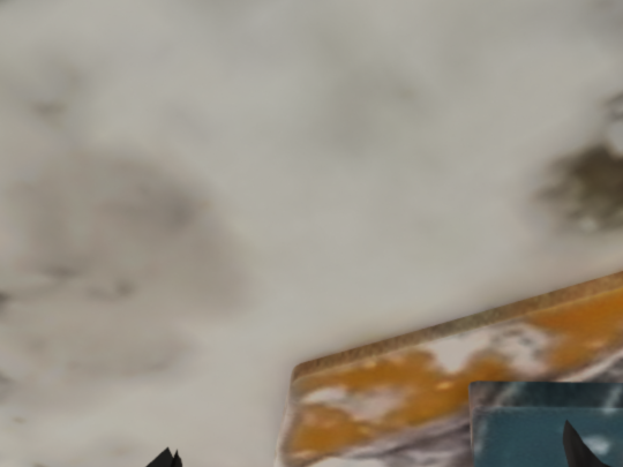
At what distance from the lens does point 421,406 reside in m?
0.192

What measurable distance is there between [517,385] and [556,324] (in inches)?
0.77

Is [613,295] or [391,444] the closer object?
[613,295]

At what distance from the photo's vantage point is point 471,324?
17.4 cm

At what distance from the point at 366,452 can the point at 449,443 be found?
0.020 metres

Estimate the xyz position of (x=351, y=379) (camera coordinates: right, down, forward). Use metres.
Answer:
(0.009, 0.032, 0.186)

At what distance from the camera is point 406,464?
0.208 metres

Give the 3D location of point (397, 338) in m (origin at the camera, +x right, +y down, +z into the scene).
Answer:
(0.019, 0.023, 0.181)

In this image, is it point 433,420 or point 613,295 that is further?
point 433,420

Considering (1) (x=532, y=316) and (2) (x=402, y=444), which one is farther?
(2) (x=402, y=444)

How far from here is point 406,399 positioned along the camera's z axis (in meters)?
0.190

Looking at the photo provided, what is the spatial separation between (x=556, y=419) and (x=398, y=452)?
0.136 ft

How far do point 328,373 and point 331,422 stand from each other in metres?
0.019

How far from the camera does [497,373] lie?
0.183 meters

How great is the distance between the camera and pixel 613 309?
0.551 feet

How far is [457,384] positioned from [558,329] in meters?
0.027

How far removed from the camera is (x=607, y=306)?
0.167 m

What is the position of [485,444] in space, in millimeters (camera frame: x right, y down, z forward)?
(39, 47, 189)

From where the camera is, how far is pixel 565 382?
7.24 inches

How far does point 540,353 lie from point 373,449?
50 millimetres

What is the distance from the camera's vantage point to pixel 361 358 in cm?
18.2
